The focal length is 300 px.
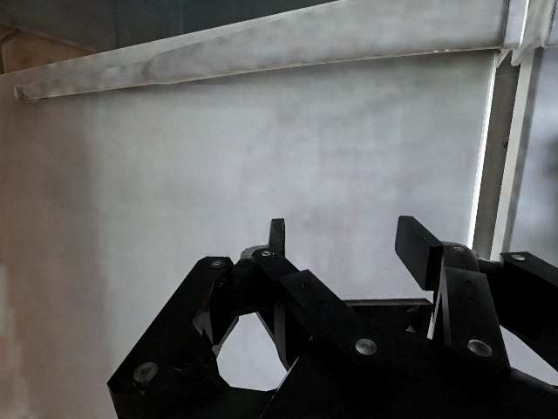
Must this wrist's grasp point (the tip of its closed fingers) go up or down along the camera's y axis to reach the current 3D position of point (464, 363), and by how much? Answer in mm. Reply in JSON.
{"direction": "down", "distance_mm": 22}

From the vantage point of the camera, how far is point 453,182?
0.620 ft

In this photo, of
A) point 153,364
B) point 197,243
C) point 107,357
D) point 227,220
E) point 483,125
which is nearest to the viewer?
point 153,364

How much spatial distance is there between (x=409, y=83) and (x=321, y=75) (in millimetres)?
59

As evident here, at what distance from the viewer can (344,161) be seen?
0.218 m

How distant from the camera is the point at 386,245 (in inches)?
8.44

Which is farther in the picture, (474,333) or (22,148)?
(22,148)

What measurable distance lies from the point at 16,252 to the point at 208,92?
453 mm

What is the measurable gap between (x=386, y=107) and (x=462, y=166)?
0.194 ft

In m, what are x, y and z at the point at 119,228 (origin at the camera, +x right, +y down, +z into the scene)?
(-0.183, 0.022, 0.351)

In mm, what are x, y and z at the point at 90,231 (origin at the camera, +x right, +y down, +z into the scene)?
(-235, 28, 379)

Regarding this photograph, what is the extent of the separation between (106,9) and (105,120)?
1.829 feet

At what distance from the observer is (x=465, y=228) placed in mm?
190

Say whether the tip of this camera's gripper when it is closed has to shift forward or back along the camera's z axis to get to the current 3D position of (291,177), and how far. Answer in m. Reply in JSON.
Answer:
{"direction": "forward", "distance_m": 0.071}

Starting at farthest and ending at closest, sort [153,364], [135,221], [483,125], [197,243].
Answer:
[135,221]
[197,243]
[483,125]
[153,364]

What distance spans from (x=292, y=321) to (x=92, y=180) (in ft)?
1.155

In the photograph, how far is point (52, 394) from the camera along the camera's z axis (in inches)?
20.06

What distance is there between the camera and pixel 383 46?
0.523ft

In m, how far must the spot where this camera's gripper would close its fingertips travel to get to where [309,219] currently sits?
0.071

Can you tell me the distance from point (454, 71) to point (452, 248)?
11.9 centimetres

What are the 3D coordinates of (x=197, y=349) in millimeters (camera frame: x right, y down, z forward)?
(-20, 35, 76)

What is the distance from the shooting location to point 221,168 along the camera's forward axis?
269mm

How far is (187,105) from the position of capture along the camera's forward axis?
0.902 ft

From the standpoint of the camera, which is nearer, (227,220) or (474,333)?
(474,333)

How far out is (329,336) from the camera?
0.072 m

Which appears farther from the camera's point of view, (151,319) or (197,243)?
(151,319)

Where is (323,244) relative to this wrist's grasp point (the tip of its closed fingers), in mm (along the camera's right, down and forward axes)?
(1, 16, 68)
